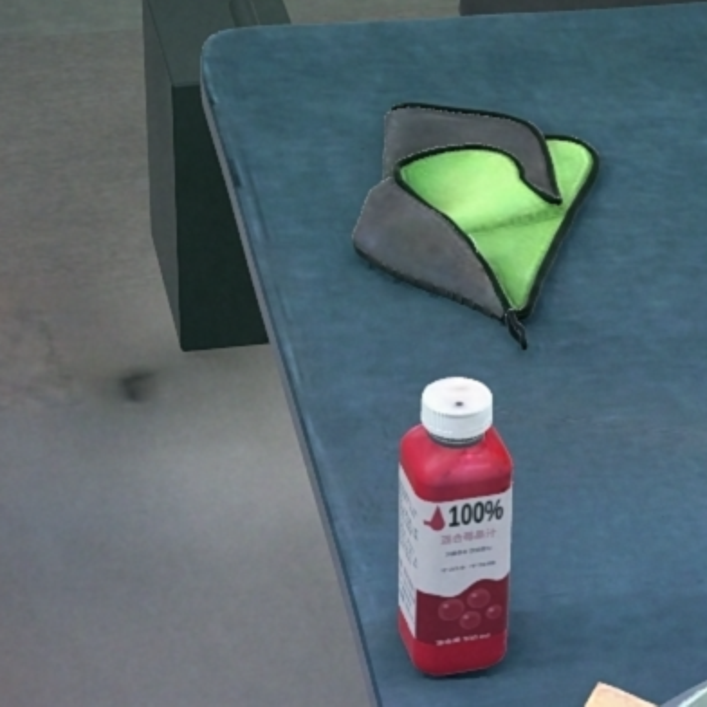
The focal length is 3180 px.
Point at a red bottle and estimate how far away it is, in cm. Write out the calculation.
Location: (473, 487)
Endpoints: (399, 549), (510, 549)
Apparent size = 510 − 399 = 111 px
Physical size ≈ 7.0 cm
Distance = focal length × physical size ÷ apparent size = 3180 × 7.0 ÷ 111 = 200.5 cm
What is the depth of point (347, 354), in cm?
223.6
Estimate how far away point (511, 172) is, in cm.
241.5
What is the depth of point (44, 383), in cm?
358.2
